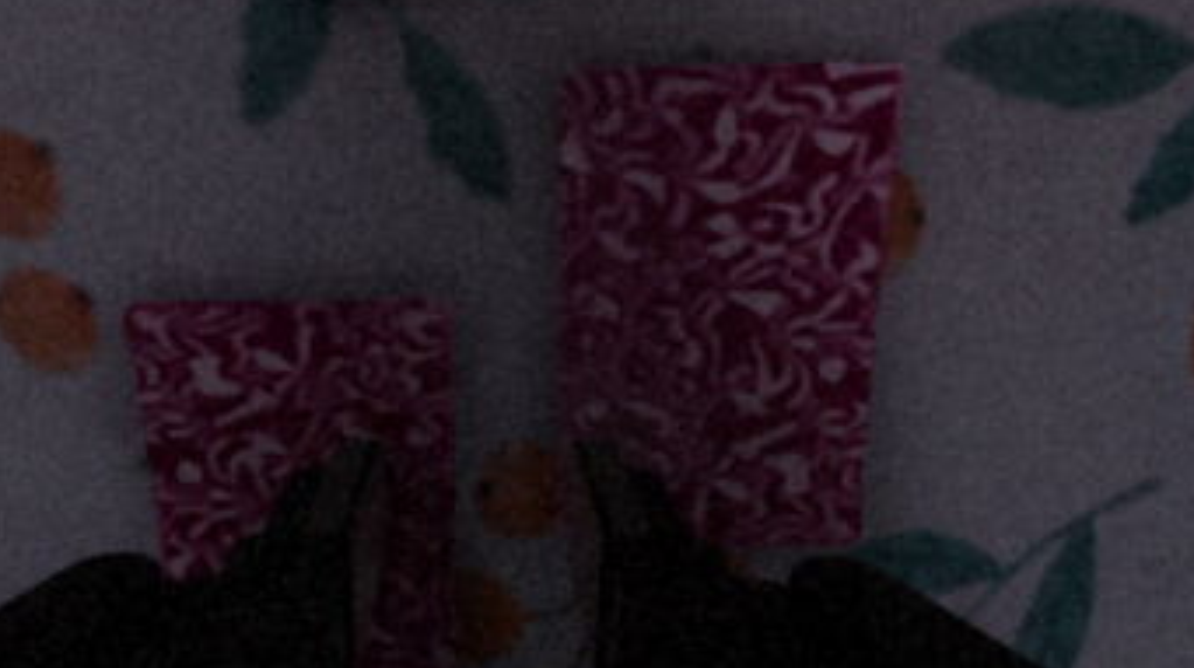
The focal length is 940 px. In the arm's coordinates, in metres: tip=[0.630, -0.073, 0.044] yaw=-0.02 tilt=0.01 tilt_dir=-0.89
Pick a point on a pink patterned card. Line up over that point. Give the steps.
Pink patterned card: at (758, 393)
Where the gripper would land: (476, 446)
Gap right in the image ~ 0.051 m
Gap up in the image ~ 0.012 m
Image right, in the arm's axes = (cos(yaw), sin(yaw)) = (cos(-0.02), sin(-0.02)) = (1.000, -0.020)
Image up, in the arm's axes = (-sin(yaw), cos(yaw)) = (0.020, 1.000)
Move = gap right * image right + gap up * image up = 0.051 * (1.000, -0.020) + 0.012 * (0.020, 1.000) = (0.051, 0.011) m
New position = tip + move = (0.630, -0.073) + (0.051, 0.011) = (0.681, -0.062) m
Length of the move = sqrt(0.051**2 + 0.011**2) = 0.052 m
Already lined up (within 0.02 m)? 0.052 >= 0.02, so no
